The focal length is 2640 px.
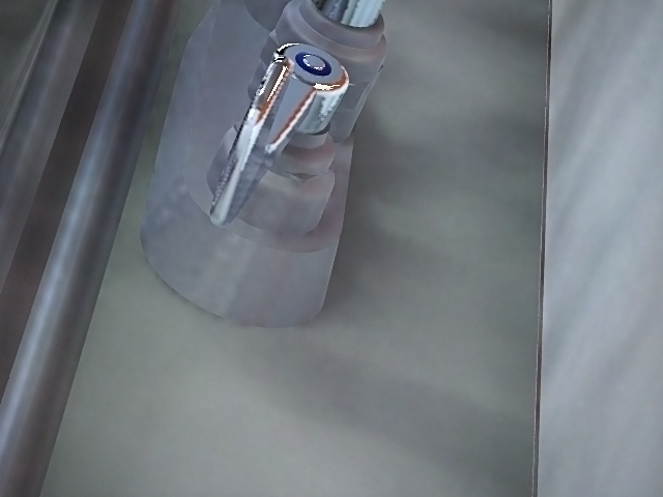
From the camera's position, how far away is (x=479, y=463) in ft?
2.229

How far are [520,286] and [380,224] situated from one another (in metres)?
0.044

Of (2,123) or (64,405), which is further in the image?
(2,123)

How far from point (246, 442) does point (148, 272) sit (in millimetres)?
65

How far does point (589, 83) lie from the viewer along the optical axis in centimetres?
80.1

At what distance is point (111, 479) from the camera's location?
618 mm

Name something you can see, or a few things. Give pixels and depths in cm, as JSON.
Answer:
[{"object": "faucet handle", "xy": [305, 75], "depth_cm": 66.8}]

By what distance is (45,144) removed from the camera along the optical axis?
2.347 ft

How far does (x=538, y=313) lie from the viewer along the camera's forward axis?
748 millimetres

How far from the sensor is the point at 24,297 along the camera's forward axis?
0.657 m

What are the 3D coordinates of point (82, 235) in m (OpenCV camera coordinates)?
(-0.065, -0.003, 0.685)

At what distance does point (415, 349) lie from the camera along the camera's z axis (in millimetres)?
710

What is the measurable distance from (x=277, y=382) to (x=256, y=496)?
0.156 feet

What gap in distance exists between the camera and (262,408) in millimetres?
663

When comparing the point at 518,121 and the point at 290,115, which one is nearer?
the point at 290,115

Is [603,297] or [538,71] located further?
[538,71]

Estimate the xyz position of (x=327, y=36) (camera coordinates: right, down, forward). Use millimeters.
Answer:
(-1, -57, 715)

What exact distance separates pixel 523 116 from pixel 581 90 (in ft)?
0.110
